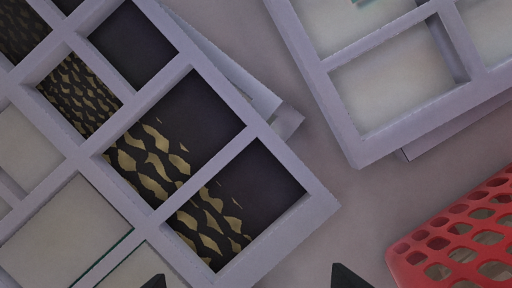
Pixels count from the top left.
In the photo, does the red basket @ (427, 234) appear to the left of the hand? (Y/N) N
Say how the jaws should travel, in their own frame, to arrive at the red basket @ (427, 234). Right by 15.1cm, down by 5.6cm, forward by 10.3cm
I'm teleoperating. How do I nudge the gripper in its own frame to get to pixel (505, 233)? Right by 15.1cm, down by 1.4cm, forward by 4.5cm
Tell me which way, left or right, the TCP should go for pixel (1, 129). Left
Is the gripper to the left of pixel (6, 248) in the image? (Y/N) N
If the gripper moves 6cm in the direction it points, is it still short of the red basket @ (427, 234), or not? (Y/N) Y
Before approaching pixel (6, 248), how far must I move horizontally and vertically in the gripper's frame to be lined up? Left by 16.8cm, down by 4.1cm
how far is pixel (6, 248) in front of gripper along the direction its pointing 7.7cm
